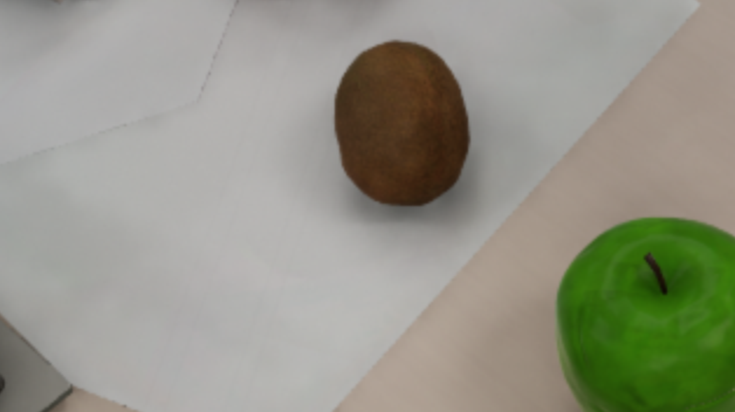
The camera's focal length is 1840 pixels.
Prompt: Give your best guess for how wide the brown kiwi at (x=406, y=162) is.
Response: About 5.4 cm.

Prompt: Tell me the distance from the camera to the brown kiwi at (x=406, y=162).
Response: Its depth is about 73.0 cm.

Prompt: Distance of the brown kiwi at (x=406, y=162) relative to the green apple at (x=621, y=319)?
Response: That's roughly 13.1 cm.

